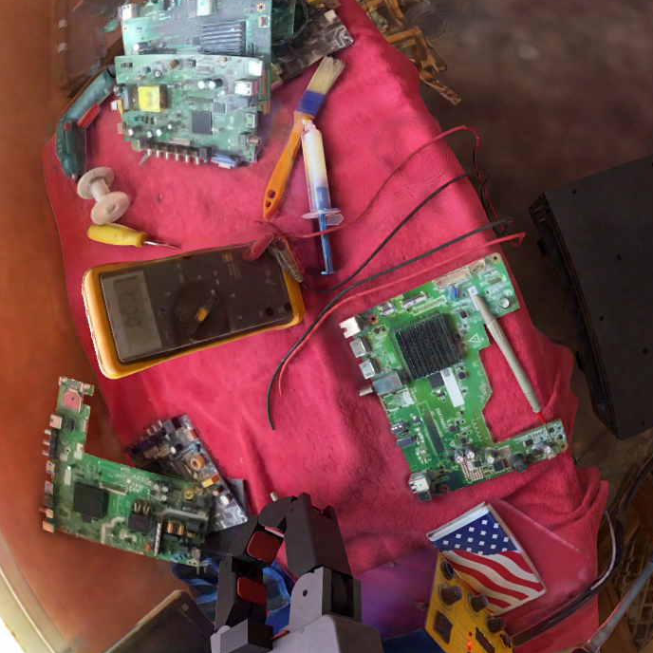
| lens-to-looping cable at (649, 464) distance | 43.8cm |
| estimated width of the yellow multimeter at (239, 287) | 8.2cm |
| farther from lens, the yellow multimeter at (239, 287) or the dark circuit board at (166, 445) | the dark circuit board |
